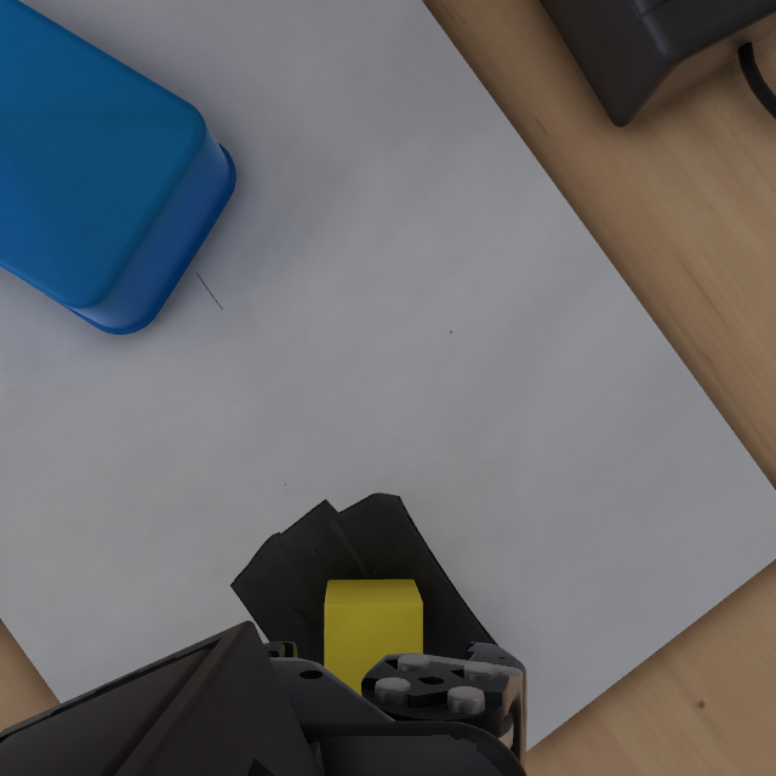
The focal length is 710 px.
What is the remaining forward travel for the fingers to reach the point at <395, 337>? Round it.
1 inch

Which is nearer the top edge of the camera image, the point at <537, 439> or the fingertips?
the point at <537, 439>

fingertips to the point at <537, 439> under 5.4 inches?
yes

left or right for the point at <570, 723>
right

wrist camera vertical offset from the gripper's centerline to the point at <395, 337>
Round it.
up by 3 inches

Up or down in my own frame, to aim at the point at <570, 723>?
down

